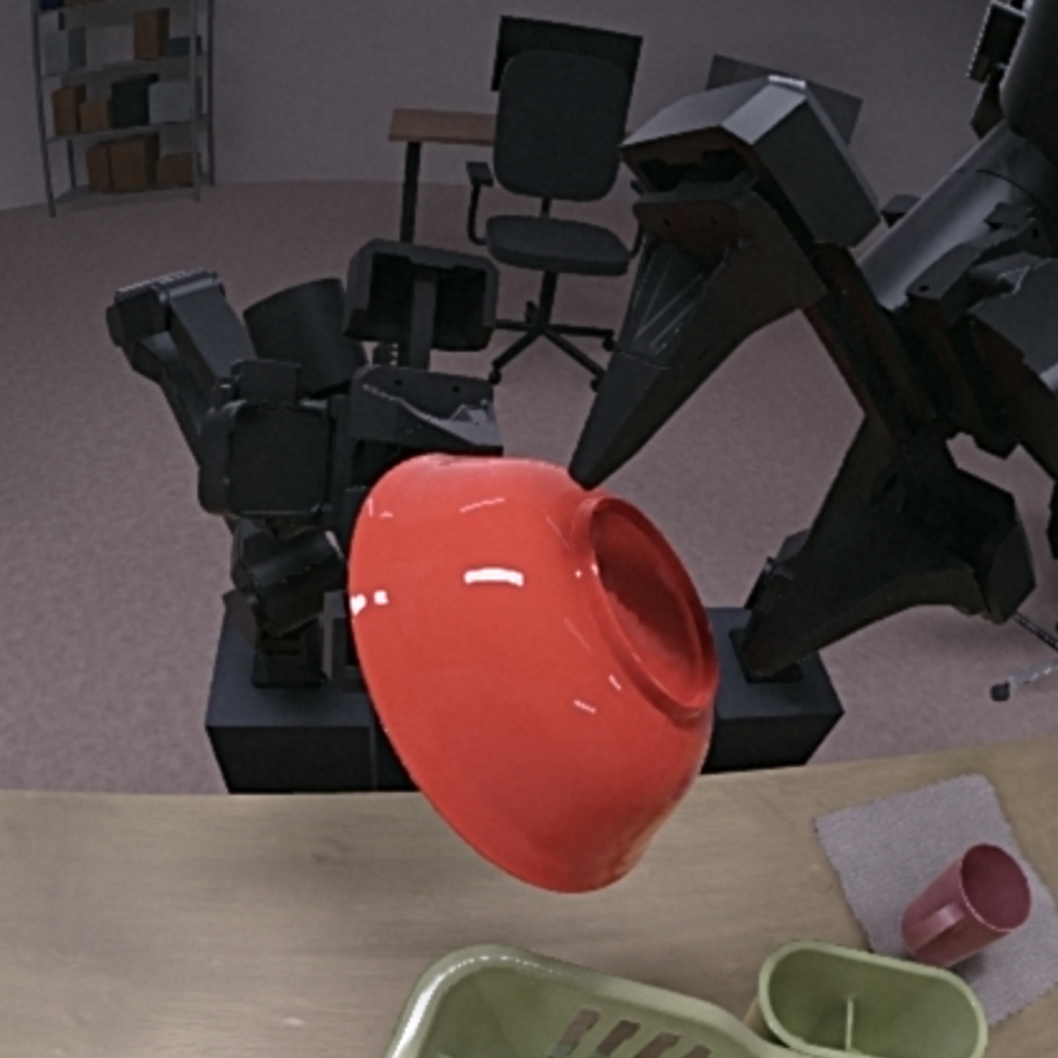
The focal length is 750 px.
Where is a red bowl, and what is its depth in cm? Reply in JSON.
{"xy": [537, 689], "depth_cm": 17.4}
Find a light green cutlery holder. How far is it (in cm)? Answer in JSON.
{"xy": [869, 995], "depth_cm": 37.3}
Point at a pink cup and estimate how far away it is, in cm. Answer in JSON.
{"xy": [932, 920], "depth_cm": 45.4}
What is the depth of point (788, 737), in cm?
70.1
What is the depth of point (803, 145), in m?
0.120
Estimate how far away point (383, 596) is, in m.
0.182
